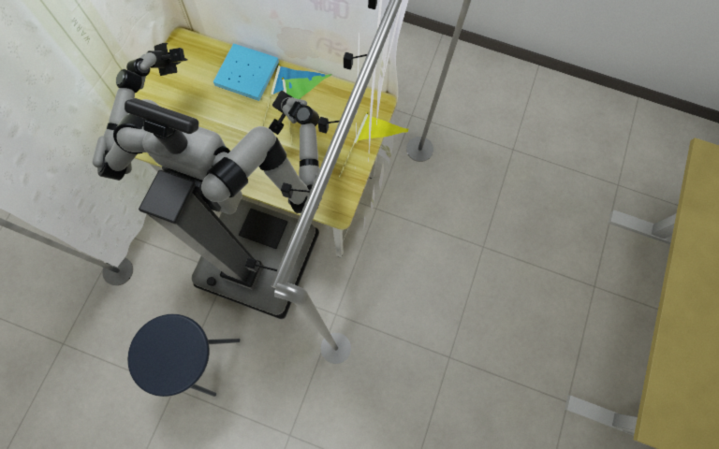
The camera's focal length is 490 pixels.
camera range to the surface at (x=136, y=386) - 234 centimetres.
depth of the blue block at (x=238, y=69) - 196 centimetres.
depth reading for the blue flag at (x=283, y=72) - 199 centimetres.
